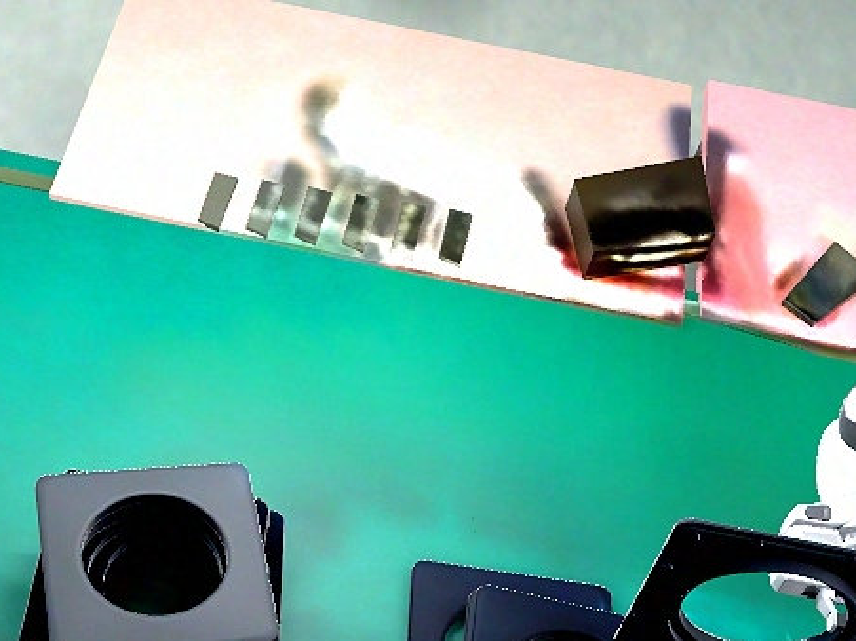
Does the width of the glossy dark box exceed 0.4m? No.
